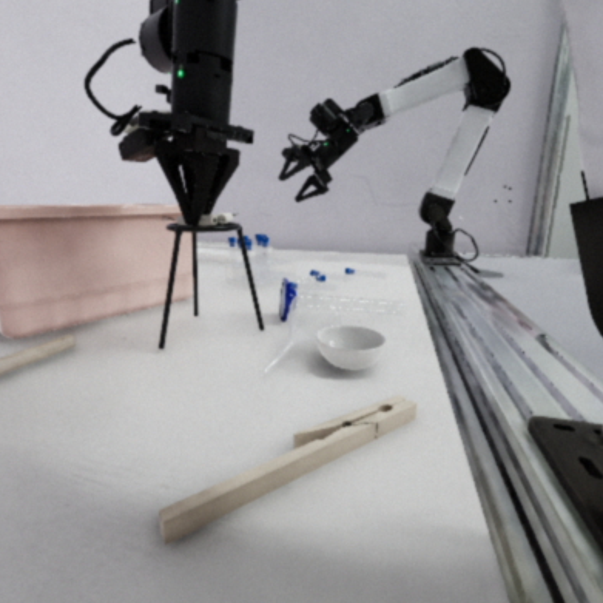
<question>What is the depth value of the clear graduated cylinder at (x=349, y=304) in centimeters? Number only.</question>
<answer>47.9</answer>
<question>The clear funnel at (x=304, y=323) nearer to the lens than the wooden test tube clamp at (x=335, y=443)? Write 1 for yes and 0 for no.</question>
<answer>0</answer>
<question>how far away is the pink storage box at (x=104, y=245) from the whitish bowl at (x=358, y=340)
I need it in centimeters. Number only.</question>
<answer>32.1</answer>
<question>Can you see whether point (x=275, y=309) or the pink storage box at (x=104, y=245) is farther from the camera?</question>
<answer>point (x=275, y=309)</answer>
<question>What's the length of the vector from the wooden test tube clamp at (x=335, y=443) to the clear graduated cylinder at (x=349, y=304) in centimeters? Number only.</question>
<answer>27.0</answer>
